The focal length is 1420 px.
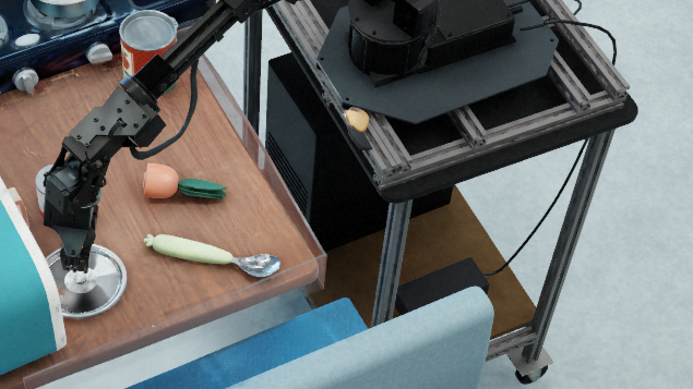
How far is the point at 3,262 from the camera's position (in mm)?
1356

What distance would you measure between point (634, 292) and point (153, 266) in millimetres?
1120

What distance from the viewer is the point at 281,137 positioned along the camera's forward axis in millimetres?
2115

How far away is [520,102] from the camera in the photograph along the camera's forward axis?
1753mm

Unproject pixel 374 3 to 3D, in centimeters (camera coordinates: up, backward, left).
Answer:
(22.1, -164.2, -3.3)

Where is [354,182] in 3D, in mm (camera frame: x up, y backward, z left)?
(18, -2101, -11)

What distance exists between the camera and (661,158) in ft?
8.56

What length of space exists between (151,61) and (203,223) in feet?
0.90

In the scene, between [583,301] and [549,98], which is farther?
[583,301]

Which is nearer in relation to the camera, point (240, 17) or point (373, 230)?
point (240, 17)

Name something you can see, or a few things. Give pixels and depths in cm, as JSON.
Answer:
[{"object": "stove knob", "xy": [99, 51], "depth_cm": 170.5}, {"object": "spoon", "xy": [176, 248], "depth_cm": 154.7}]

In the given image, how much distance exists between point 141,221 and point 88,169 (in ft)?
0.79

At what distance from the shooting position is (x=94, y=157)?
4.409 feet

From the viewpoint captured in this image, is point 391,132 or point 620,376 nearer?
point 391,132

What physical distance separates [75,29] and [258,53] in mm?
414

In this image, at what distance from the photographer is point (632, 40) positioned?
2.79 m

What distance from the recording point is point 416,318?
56.24 inches

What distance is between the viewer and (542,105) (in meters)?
1.75
